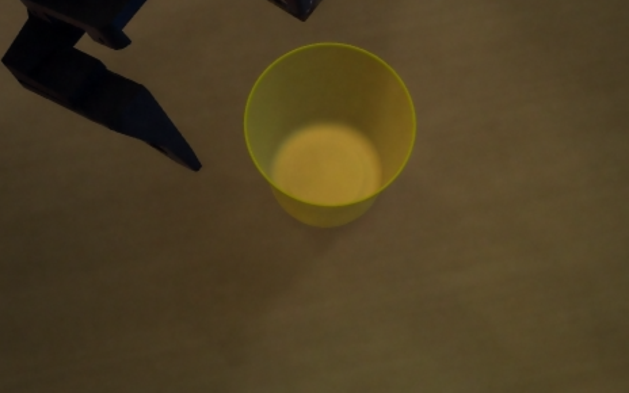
How far from the camera would you say the yellow plastic cup at [357, 147] is? Report lengths in metres. Tell me briefly.
About 0.790m from the camera.
The surface at [34, 259] from the yellow plastic cup at [357, 147], distance? Report lengths in metres. Tell me briefly.
Best guess: 0.167m.
What's the depth to the surface at [27, 136]? Report lengths in metres. Tell me briefly.
Close to 0.789m.
How far are the surface at [521, 79] and the surface at [278, 283] from each other? Report lengths in metres. Tell me briefly.
Close to 0.162m.
Tell me how far it is between the surface at [289, 259] and the surface at [311, 256]. Report lengths in metres. Tell me briefly.
Roughly 0.011m in a straight line.
Give me the range from the camera to the surface at [278, 283]. Report lengths in metres. Tell me briefly.
Somewhere near 0.771m.
what is distance of the surface at [289, 259] to the camera
Report lengths in metres. Tell me briefly.
About 0.775m from the camera.
